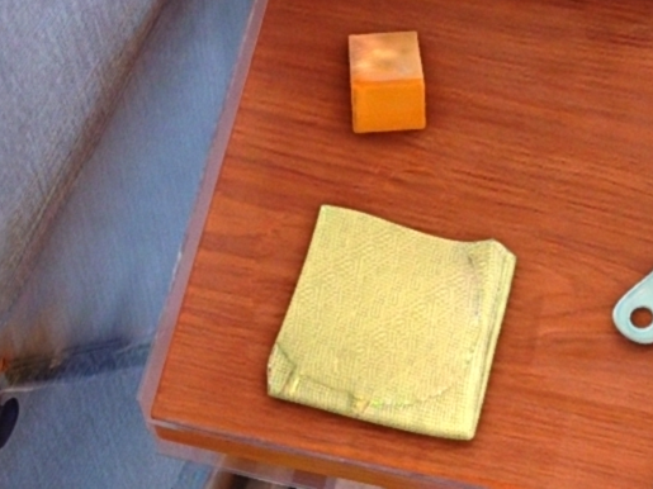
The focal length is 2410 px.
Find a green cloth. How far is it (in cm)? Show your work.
Position in the image: (422, 338)
Endpoints: (293, 296), (495, 345)
Apparent size = √((495 − 293)² + (345 − 296)²) = 208 px
Real size ≈ 10.6 cm
Distance = focal length × real size ÷ apparent size = 2410 × 10.6 ÷ 208 = 122.8 cm
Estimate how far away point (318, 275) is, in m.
1.236
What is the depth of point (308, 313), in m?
1.228
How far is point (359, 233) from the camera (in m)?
1.246
